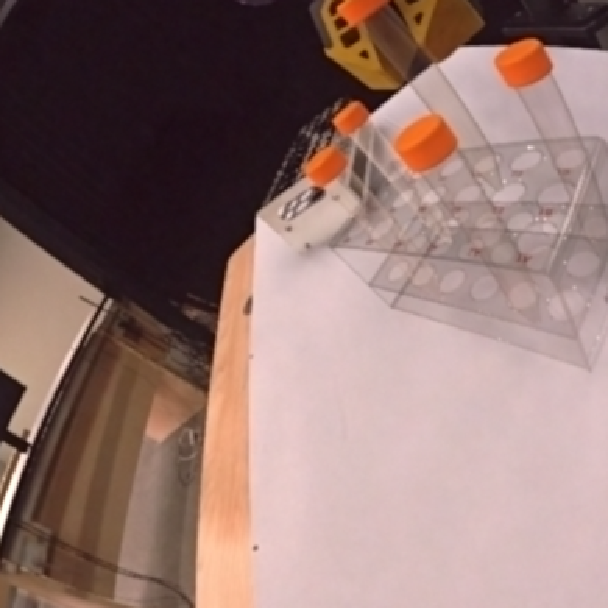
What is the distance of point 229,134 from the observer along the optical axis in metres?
1.245

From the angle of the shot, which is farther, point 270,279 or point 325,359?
point 270,279

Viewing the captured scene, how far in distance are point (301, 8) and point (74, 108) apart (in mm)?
874

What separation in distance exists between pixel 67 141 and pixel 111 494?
4.335 ft

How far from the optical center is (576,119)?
234 mm

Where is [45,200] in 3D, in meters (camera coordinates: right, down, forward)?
(-1.024, -0.417, 1.246)

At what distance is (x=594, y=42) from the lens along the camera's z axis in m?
0.923

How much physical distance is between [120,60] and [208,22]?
322 millimetres

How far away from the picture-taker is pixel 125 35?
3.207 ft

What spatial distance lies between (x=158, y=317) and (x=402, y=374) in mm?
1395

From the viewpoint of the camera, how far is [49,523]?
94.4 cm

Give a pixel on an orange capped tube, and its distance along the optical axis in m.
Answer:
(463, 127), 0.150 m

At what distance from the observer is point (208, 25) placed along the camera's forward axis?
3.369 ft

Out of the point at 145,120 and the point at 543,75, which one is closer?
the point at 543,75

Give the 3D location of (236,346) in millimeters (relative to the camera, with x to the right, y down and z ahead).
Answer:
(-87, 54, 481)

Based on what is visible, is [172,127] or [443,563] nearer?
[443,563]

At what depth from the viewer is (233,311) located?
1.852ft

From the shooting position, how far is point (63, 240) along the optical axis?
1240 millimetres
